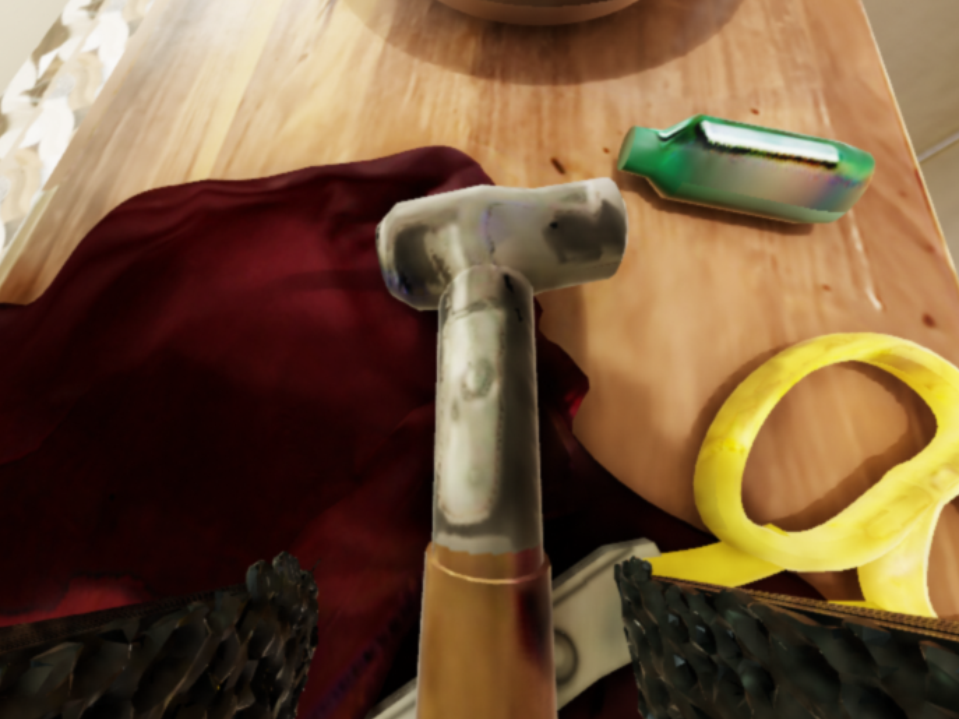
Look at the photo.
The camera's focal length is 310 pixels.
- left-right and up-down from the tool axis to the small green cylinder seen at x=723, y=166: right by 0.084 metres; up by 0.110 metres
- measured fingertip distance to the spot at pixel x=894, y=285: 0.171 metres
- the spot at pixel x=705, y=393 lateral side vs the fingertips: right
- Wrist camera up/down from the tool axis toward the spot at pixel x=705, y=393: up
